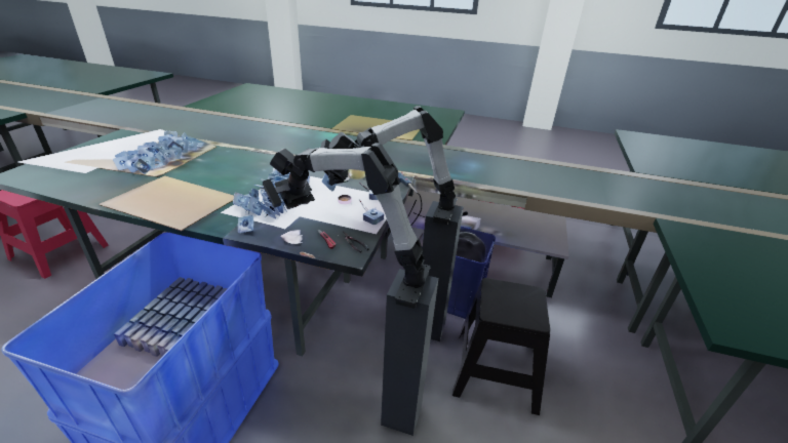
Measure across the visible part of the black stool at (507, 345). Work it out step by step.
Real span ≈ 36.9 cm
Endpoints: (463, 340), (547, 351)
Span in pixels = √((547 − 463)² + (351 − 340)²) = 85 px
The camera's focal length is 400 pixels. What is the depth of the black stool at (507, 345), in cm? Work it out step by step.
Depth = focal length × real span / span in pixels = 400 × 36.9 / 85 = 173.6 cm
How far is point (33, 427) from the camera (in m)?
1.618
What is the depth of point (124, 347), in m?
1.480
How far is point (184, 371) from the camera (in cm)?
126.6
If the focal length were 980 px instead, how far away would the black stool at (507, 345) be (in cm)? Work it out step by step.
Depth = focal length × real span / span in pixels = 980 × 36.9 / 85 = 425.4 cm
